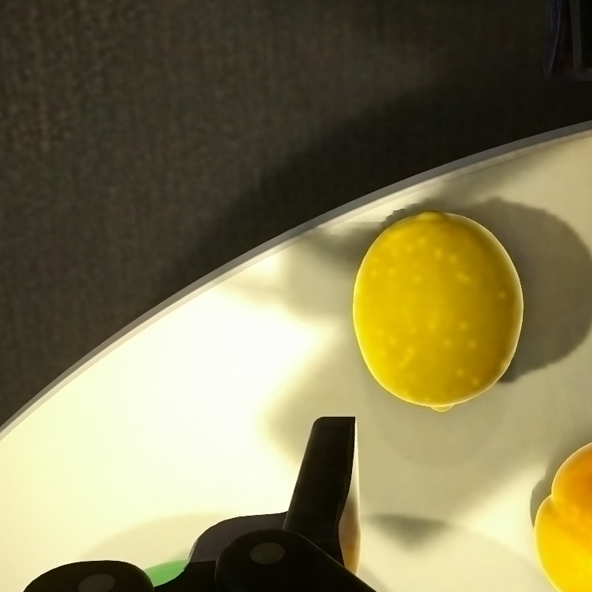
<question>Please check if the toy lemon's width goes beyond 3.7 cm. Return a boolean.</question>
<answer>True</answer>
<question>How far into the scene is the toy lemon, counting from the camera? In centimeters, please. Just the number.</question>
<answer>27.3</answer>
